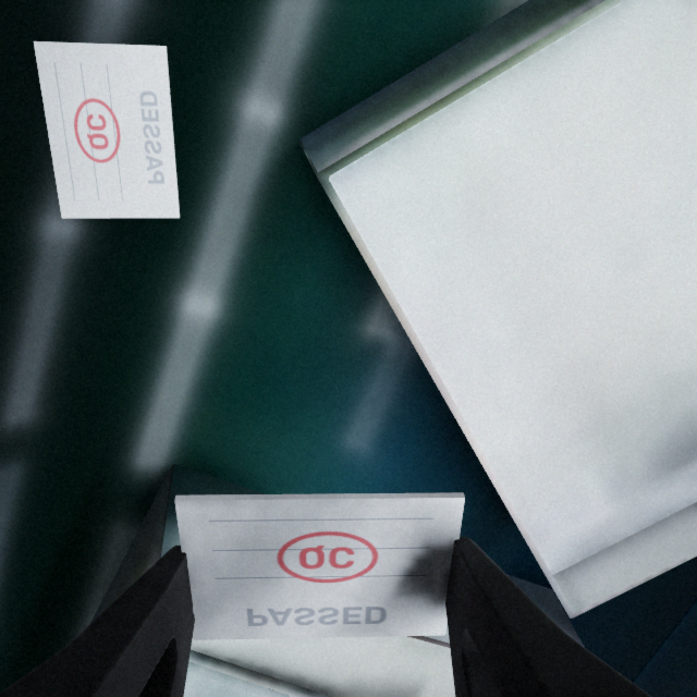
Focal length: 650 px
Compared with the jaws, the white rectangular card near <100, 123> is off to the left.
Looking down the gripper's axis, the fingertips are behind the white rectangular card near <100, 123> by 101 mm.
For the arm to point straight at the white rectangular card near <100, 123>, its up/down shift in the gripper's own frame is 63 mm up.
